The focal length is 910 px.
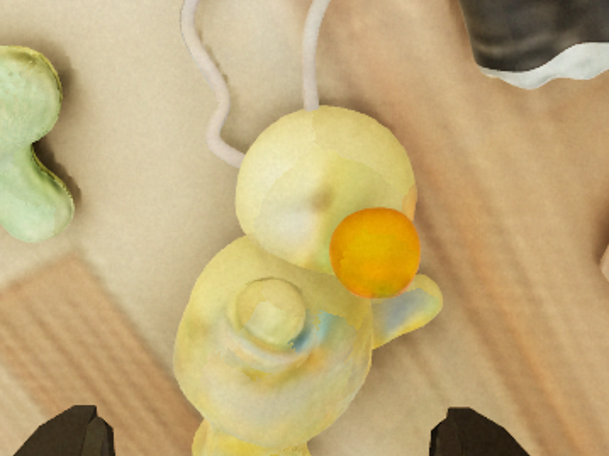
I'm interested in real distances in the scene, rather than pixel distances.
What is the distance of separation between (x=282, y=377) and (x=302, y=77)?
0.168ft

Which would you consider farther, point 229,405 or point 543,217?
point 543,217

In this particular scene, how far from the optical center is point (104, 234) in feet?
0.585

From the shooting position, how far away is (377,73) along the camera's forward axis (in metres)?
0.166

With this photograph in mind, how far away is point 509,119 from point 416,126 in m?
0.017

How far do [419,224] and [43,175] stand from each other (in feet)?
0.238

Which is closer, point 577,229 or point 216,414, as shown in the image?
point 216,414

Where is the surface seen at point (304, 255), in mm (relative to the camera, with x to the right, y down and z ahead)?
(0, 5, 152)

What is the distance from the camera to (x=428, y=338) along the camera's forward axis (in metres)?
0.191

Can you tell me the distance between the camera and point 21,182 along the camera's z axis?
0.158 meters

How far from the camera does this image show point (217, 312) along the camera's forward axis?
0.501 ft

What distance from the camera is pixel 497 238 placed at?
182 millimetres

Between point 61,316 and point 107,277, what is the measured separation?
14mm

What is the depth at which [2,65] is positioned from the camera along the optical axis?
14.5 centimetres

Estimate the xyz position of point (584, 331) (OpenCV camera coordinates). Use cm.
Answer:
(5.8, 2.2, 19.2)

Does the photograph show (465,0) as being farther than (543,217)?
No

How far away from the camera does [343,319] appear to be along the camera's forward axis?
15.6 cm

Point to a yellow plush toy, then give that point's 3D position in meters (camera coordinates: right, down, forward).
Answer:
[255,368], at (-0.008, 0.023, 0.149)
